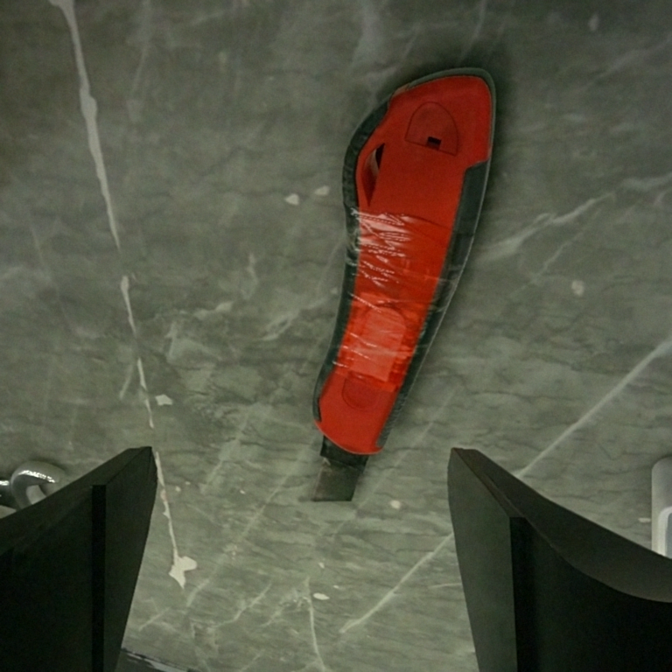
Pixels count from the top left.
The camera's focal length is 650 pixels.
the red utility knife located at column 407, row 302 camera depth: 20.1 centimeters
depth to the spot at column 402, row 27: 17.2 centimeters
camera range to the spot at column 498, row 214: 19.5 centimeters
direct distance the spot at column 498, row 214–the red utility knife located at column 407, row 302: 3.8 centimeters
